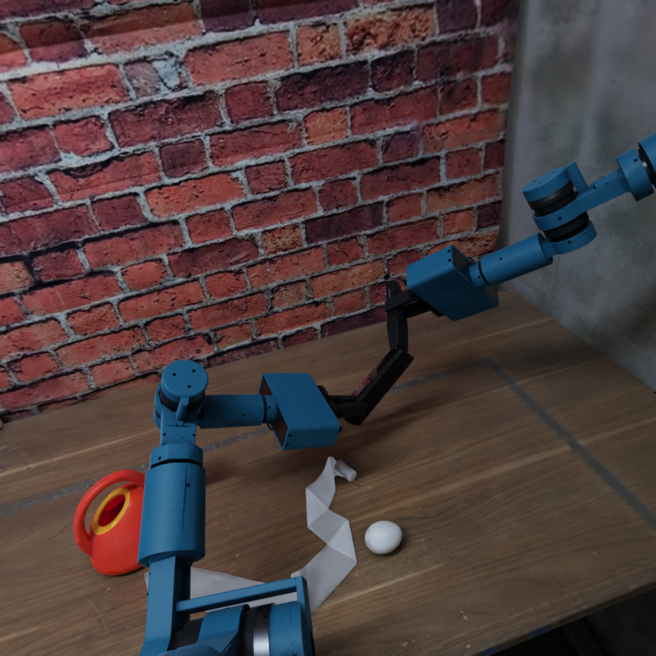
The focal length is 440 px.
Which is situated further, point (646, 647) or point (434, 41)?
point (646, 647)

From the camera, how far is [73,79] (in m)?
0.740

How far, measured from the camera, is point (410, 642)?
1.799 ft

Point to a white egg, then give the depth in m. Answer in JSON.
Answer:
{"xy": [390, 538], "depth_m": 0.626}

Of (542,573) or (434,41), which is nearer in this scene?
(542,573)

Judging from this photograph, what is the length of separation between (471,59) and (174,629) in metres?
1.067

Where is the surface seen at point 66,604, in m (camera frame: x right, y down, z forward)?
(-0.387, 0.410, 0.646)

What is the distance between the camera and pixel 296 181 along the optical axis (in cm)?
92.5

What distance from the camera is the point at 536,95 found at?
0.950 m

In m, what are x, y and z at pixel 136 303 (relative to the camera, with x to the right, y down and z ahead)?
(-0.421, -0.053, 0.956)

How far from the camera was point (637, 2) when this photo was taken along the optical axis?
0.694 metres

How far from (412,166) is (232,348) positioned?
0.607 metres

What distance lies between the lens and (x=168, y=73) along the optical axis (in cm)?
77.2

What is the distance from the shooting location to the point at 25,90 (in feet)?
2.386

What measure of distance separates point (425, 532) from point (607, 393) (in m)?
0.475

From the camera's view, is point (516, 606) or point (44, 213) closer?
point (516, 606)

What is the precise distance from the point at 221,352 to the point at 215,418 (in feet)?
1.616

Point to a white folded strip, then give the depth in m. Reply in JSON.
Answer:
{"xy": [342, 551], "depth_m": 0.652}

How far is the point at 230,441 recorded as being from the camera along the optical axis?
2.867 ft
